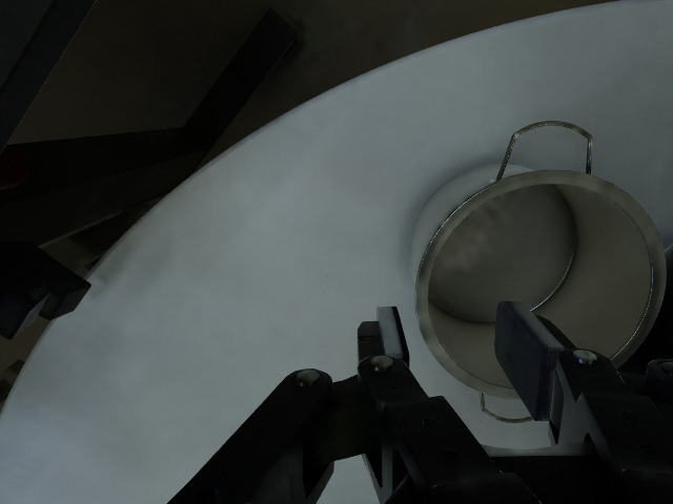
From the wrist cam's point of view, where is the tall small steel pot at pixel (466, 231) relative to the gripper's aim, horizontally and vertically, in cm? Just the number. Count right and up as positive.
+3.0, +1.0
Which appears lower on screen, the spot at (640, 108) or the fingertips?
the fingertips
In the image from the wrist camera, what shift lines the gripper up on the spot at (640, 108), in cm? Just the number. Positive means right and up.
+11.1, +7.3
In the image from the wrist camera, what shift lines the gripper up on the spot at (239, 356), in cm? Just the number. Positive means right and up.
-9.6, -6.6
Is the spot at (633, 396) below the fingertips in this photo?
yes
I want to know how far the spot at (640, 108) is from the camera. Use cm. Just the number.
23.5
